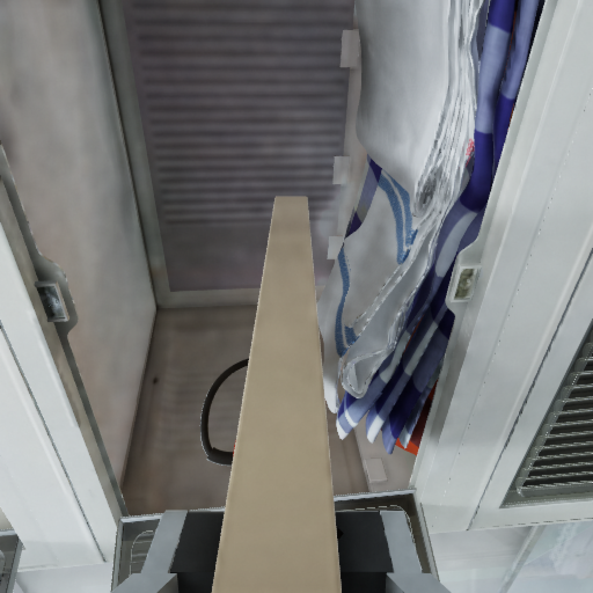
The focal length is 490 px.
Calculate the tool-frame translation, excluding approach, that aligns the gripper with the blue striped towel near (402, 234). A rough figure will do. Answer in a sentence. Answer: Jog 0.07 meters to the right and 0.02 meters up.
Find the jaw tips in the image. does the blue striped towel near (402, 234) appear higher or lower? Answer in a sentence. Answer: In the image, the blue striped towel near (402, 234) appears higher than the jaw tips.
